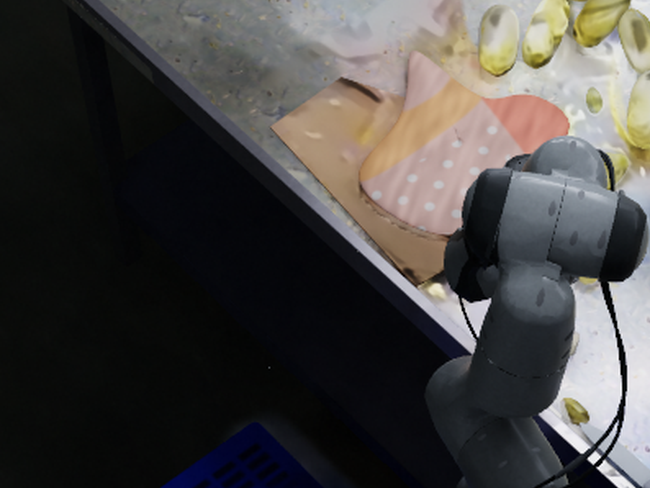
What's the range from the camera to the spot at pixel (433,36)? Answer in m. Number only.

4.16

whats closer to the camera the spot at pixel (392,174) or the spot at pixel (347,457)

spot at pixel (392,174)

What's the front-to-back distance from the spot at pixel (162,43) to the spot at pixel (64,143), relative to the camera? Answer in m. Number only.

0.95

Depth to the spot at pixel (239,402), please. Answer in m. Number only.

4.73

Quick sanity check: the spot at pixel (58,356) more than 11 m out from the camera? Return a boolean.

False

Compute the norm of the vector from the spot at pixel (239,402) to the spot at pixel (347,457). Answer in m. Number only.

0.23

